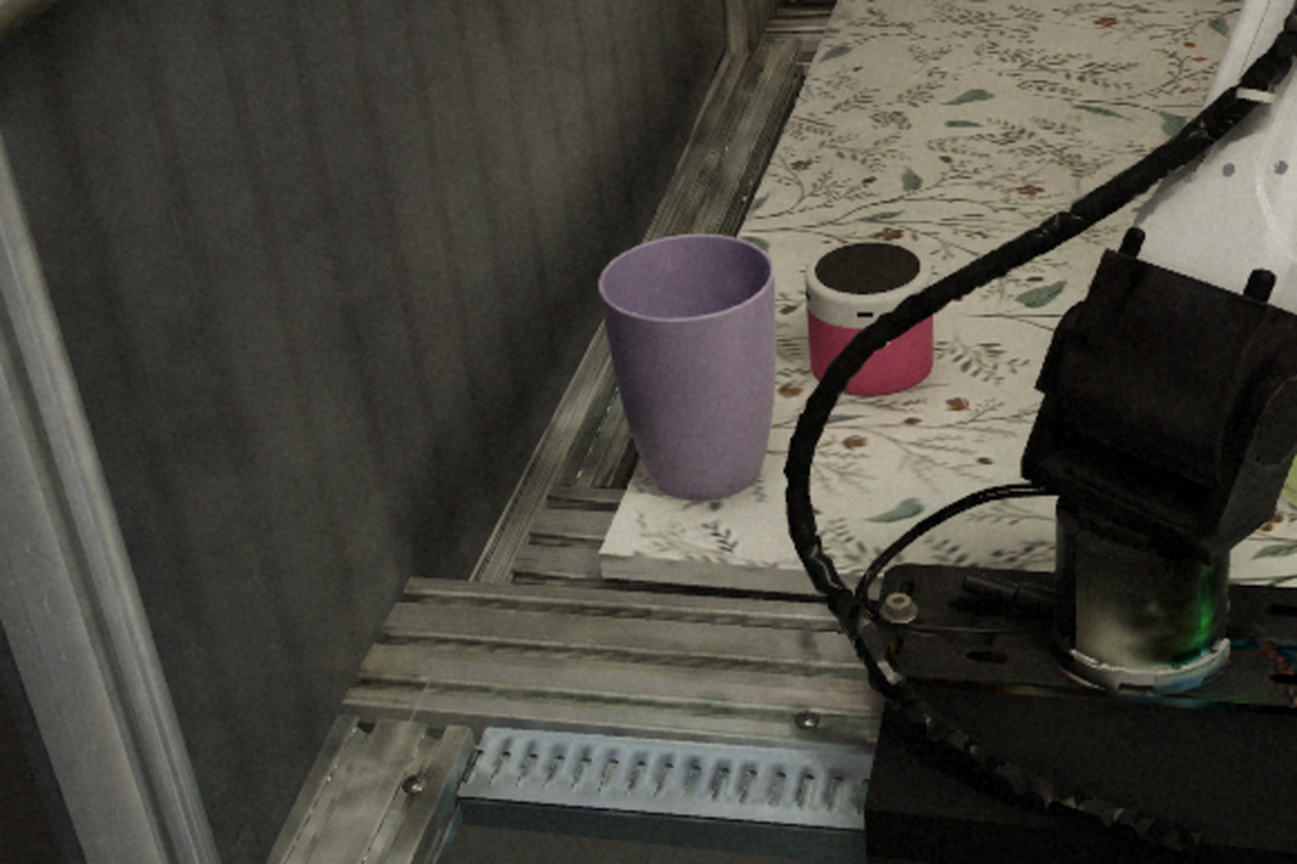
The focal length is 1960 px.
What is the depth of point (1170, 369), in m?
0.672
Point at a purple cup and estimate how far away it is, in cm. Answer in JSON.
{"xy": [675, 378], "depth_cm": 85.2}
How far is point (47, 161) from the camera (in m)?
0.579
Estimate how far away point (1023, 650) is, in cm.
74.7
